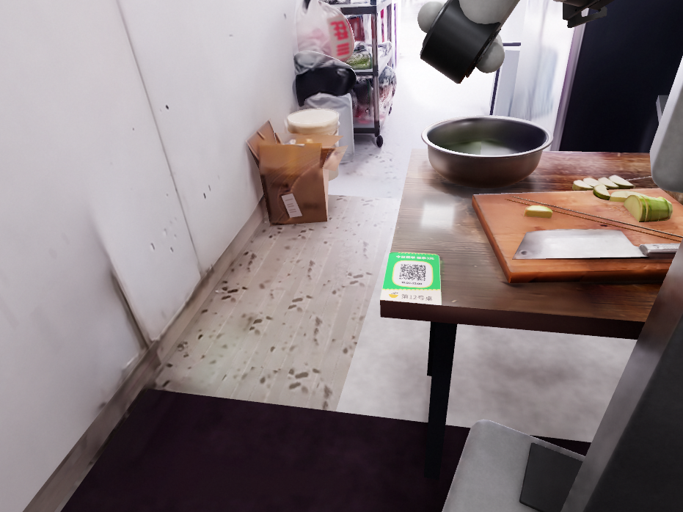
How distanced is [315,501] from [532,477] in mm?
533

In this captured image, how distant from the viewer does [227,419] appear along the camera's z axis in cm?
132.5

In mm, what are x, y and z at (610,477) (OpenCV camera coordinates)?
(285, 234, 449)

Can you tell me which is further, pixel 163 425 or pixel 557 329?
pixel 163 425

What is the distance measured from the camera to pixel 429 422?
99.7cm

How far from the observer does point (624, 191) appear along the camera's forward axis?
774mm

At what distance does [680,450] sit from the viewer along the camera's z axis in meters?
0.39

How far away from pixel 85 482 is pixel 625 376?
133.0 centimetres

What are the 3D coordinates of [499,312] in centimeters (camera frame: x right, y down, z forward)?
(21.6, 7.7, 58.1)

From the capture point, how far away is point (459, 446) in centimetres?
119.5

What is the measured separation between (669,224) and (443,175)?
1.325ft

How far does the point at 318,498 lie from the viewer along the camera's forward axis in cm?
110.8

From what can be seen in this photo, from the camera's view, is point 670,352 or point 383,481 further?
point 383,481

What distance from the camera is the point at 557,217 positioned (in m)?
0.73

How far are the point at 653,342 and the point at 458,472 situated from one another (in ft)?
2.29

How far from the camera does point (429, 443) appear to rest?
1043 mm

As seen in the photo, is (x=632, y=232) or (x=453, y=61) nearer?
(x=453, y=61)
